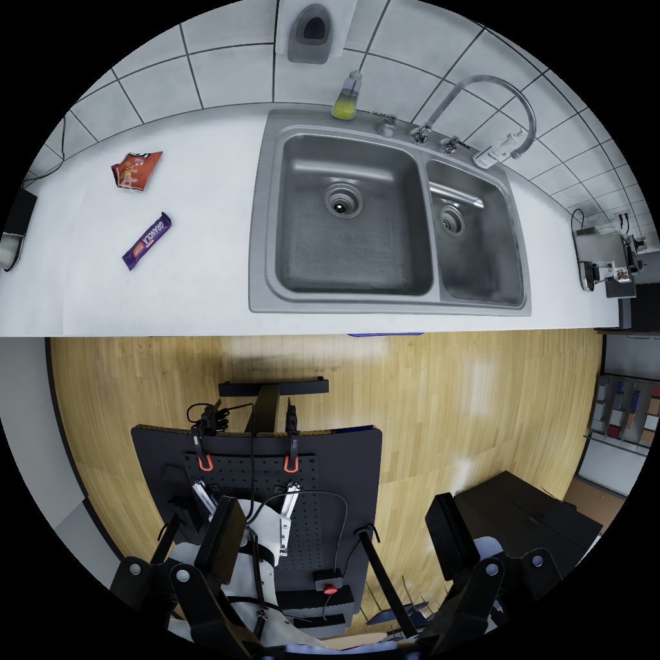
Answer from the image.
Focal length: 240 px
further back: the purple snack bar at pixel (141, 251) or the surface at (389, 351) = surface at (389, 351)
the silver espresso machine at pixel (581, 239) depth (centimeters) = 62
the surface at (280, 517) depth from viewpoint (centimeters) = 38
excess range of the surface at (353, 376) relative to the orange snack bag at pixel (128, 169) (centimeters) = 106
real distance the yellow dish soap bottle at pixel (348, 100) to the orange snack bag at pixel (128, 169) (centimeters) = 54
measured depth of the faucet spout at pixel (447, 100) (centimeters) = 31
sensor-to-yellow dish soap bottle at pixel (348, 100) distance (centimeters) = 38
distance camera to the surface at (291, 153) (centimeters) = 49
